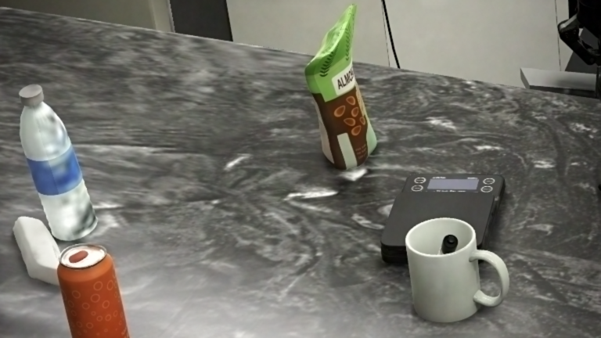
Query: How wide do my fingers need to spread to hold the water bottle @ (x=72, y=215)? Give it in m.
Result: 0.06 metres
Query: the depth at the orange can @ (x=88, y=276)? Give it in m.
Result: 2.18 metres
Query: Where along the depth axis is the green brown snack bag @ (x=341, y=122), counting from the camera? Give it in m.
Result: 2.54 metres
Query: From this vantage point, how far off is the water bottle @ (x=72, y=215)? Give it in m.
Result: 2.51 metres
